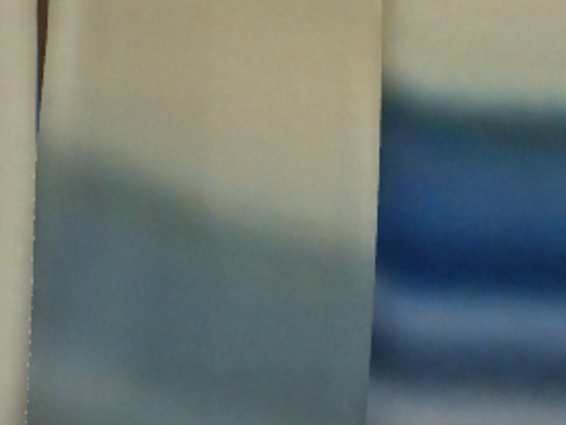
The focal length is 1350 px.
<question>Where along the depth axis is the spot at pixel (334, 133), counting from the camera?</question>
<answer>8.0 centimetres</answer>
<question>How far is the spot at pixel (86, 328) from the spot at pixel (334, 133)?</question>
<answer>1.9 centimetres</answer>
<question>I want to know how far the spot at pixel (293, 96) is from the camera.</question>
<answer>8.0 centimetres</answer>
<question>What's the depth of the spot at pixel (52, 249) in this frame?</question>
<answer>7.7 centimetres</answer>
